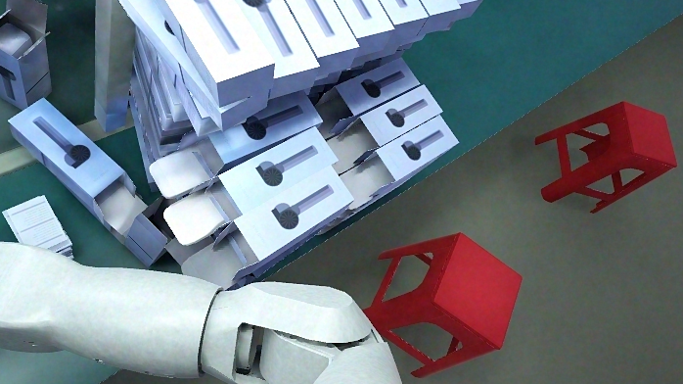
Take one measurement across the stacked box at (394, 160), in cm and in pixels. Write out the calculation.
True size ≈ 6.9 cm
Edge pixels: (385, 145), (405, 177)
Size in pixels = √((405 - 385)² + (177 - 145)²) = 38 px
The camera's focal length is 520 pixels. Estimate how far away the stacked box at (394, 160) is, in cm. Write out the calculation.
Depth = focal length × true size / size in pixels = 520 × 6.9 / 38 = 94.4 cm
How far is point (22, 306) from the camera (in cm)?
52.0
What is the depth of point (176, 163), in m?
0.784
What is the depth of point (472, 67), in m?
1.505
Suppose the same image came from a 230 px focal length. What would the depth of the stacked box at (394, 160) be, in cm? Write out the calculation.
Depth = focal length × true size / size in pixels = 230 × 6.9 / 38 = 41.8 cm
